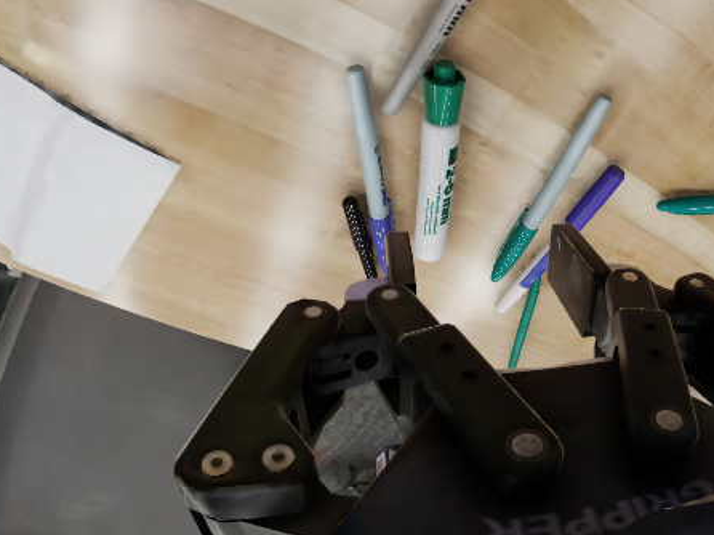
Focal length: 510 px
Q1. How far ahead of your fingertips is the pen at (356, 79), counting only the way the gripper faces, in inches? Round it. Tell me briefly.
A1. Around 3 in forward.

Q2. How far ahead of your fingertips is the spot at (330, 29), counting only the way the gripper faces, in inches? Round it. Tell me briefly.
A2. Around 3 in forward.

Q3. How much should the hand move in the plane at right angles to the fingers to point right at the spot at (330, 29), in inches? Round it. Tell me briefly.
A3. Move 2 in left and 3 in up.

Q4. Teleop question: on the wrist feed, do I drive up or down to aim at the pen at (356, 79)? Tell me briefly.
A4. Looks like up.

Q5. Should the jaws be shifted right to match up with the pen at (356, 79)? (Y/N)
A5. N

